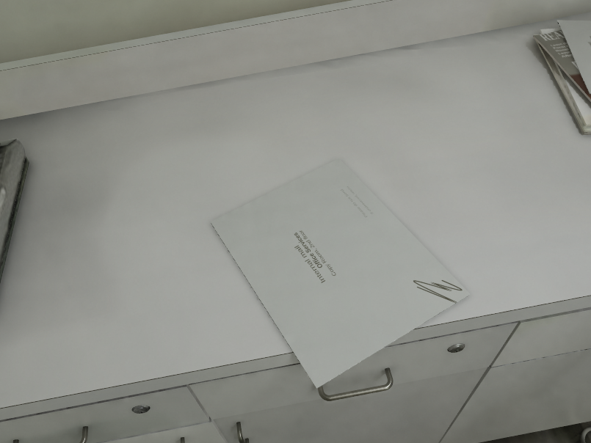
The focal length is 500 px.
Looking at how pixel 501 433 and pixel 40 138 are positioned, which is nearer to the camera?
pixel 40 138

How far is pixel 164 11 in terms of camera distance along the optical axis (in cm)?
87.2

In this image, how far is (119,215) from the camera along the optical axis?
30.68 inches

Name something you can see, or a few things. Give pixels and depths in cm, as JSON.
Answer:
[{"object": "large envelope", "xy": [364, 298], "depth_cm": 66.3}]

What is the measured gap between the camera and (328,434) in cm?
97.0

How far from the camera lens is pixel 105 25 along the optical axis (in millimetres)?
869

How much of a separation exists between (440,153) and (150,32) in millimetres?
556

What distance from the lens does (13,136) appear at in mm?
914

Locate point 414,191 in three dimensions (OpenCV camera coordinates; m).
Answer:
(0.181, -0.046, 0.774)

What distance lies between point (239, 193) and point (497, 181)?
0.395 meters

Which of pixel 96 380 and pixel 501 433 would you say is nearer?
pixel 96 380

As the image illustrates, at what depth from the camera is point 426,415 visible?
0.981 meters

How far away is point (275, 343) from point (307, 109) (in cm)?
45.1

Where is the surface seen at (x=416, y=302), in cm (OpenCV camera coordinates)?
(15.6, 10.5, 65.5)

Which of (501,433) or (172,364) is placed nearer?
(172,364)

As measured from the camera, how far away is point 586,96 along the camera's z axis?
843 mm

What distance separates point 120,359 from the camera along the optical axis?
631 millimetres

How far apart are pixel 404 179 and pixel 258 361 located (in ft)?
1.192
